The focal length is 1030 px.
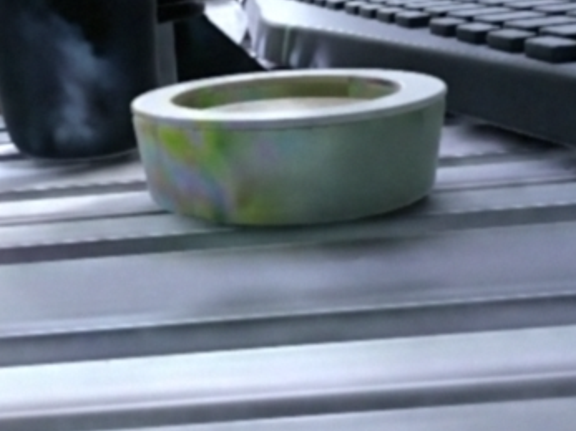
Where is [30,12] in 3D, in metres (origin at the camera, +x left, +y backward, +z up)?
(0.053, -0.206, 0.042)

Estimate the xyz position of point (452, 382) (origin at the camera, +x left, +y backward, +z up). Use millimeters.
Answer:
(-16, -106, -17)

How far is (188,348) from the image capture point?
0.124 metres

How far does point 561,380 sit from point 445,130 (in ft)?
0.429

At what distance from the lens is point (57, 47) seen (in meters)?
0.208

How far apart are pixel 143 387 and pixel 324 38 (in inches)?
8.14

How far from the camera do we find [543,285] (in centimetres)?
13.3

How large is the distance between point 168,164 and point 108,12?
0.063 m

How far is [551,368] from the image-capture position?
0.357 feet

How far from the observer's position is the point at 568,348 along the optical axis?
0.114 meters

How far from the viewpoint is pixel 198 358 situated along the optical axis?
113 mm

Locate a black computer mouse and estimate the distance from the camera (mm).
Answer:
(77, 42), 210 mm

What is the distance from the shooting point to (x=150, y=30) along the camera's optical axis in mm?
226

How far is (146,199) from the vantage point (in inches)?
7.25

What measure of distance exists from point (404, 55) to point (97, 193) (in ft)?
0.297
